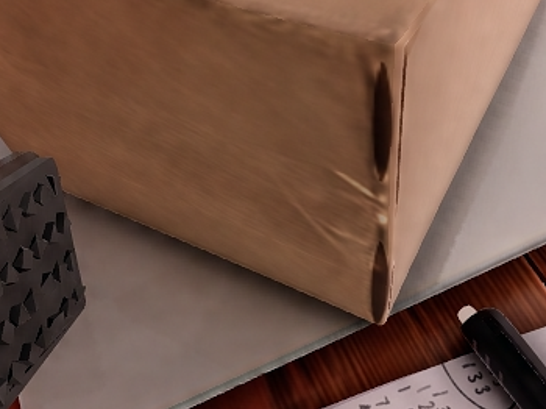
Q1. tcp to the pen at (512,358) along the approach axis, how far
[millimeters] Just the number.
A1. 75

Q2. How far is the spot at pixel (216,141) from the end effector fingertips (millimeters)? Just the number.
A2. 63

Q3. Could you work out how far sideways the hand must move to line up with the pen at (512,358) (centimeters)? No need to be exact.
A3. right: 5

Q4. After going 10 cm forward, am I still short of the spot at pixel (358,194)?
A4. no

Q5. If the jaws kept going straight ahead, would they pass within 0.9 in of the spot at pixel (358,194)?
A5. yes

